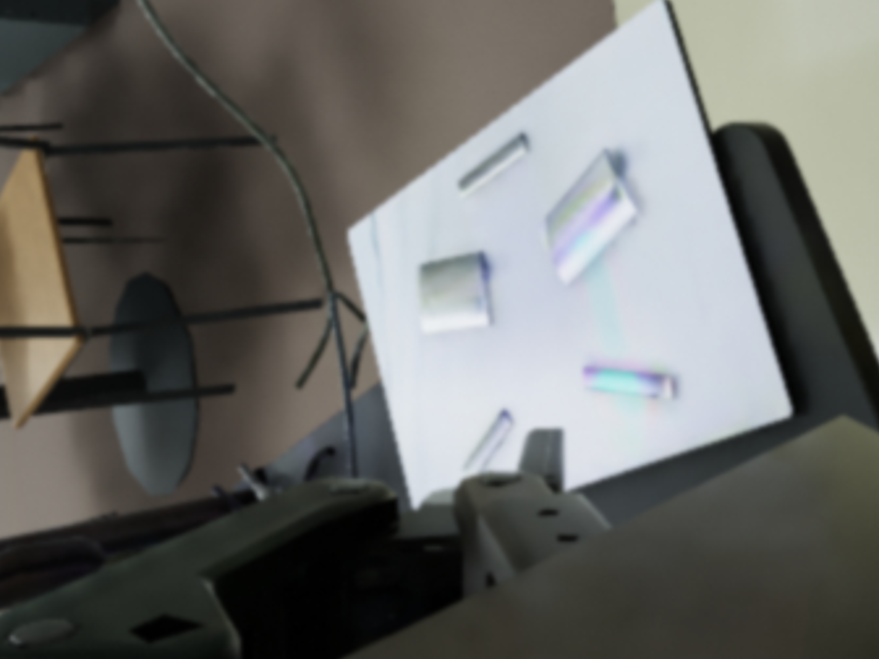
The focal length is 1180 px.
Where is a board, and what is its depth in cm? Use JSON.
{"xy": [503, 278], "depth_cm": 62.1}
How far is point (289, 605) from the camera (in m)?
0.145
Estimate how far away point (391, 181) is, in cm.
210.7
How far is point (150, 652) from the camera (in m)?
0.096
